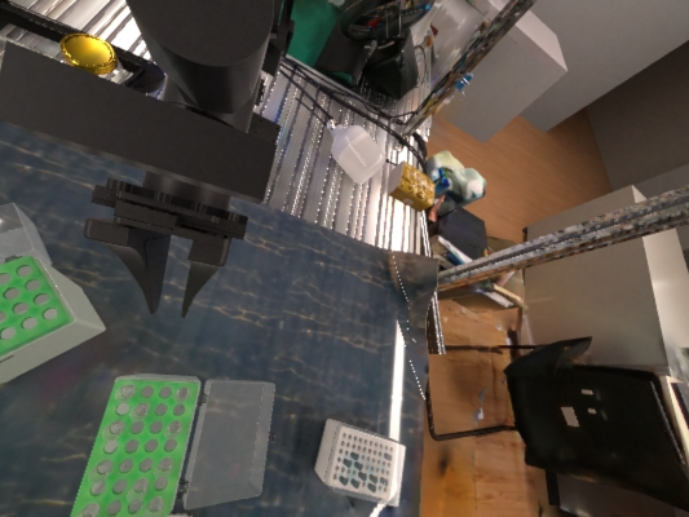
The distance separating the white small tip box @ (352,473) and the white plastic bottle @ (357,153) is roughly 23.9 inches.
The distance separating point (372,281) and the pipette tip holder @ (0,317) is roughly 23.8 inches.
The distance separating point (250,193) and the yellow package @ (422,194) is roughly 26.5 inches.
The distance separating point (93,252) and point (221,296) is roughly 8.1 inches.
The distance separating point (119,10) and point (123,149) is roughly 30.8 inches.
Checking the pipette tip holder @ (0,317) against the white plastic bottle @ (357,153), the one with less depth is the pipette tip holder.
